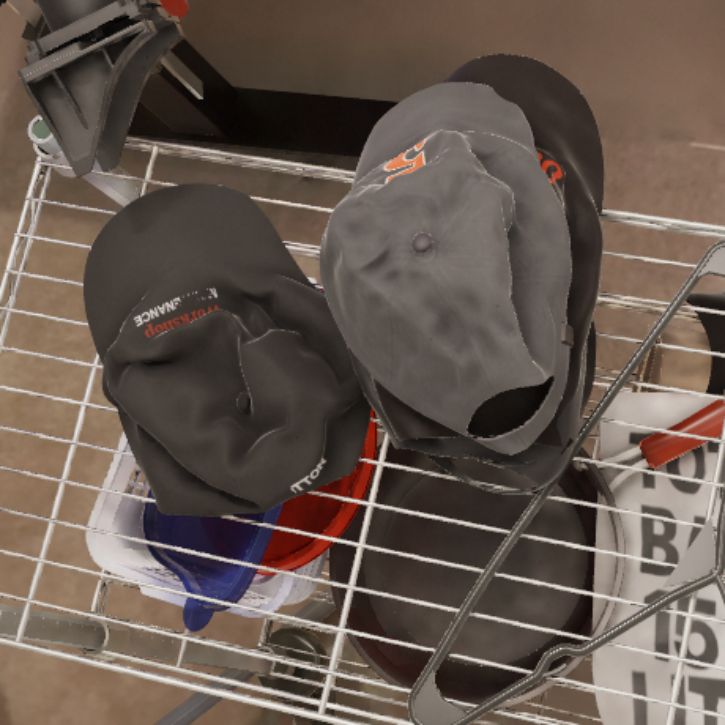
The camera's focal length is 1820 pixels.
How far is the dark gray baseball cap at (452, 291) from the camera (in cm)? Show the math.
True size ≈ 20.8 cm
Edges: (400, 400), (531, 132)
Apparent size = √((531 − 400)² + (400 − 132)²) = 298 px
Depth = focal length × true size / apparent size = 1820 × 20.8 / 298 = 127.0 cm
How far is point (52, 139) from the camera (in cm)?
141.6
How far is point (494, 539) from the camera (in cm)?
158.4
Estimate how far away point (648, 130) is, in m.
2.391
